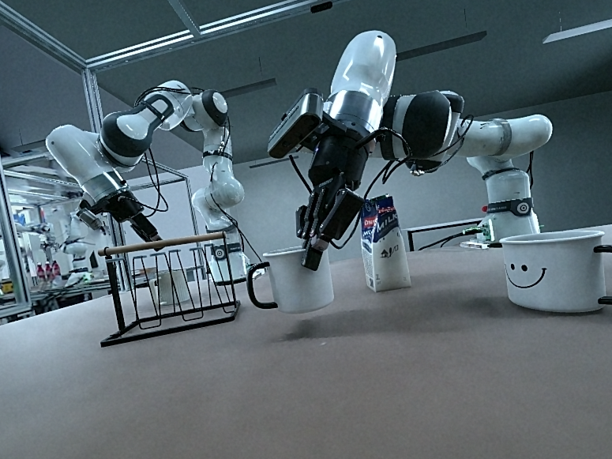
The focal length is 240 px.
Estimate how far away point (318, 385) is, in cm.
21.9
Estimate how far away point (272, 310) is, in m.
0.483
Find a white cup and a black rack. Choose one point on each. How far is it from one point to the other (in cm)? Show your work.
White cup: pixel (301, 295), depth ≈ 31.1 cm
Black rack: pixel (103, 343), depth ≈ 41.3 cm
Gap across the image ≈ 35.9 cm
Depth gap = 41.3 - 31.1 = 10.2 cm
Straight-line distance = √(gap across the image² + depth gap²) = √(35.9² + 10.2²) = 37.3 cm
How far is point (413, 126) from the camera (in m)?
0.362
